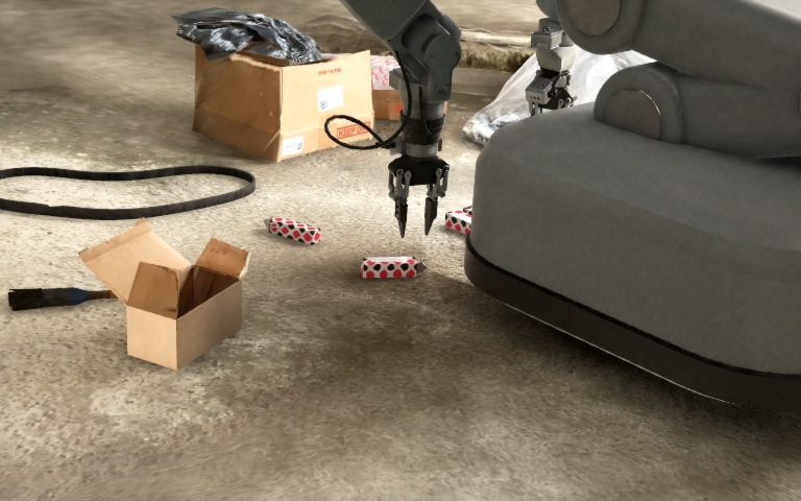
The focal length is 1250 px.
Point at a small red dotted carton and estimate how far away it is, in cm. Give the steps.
Pixel: (406, 269)
Endpoints: (360, 267), (426, 267)
Size in pixels = 426 - 360 = 66 px
Real size ≈ 10.1 cm
Depth = focal length × real size / size in pixels = 1250 × 10.1 / 66 = 191.3 cm
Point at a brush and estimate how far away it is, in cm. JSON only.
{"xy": [21, 297], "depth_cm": 173.4}
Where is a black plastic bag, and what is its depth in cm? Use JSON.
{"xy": [215, 22], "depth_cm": 249.2}
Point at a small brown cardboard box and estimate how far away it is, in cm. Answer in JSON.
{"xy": [179, 309], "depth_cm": 171.0}
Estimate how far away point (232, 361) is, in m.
1.62
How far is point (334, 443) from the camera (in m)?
1.45
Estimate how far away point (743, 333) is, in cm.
142.8
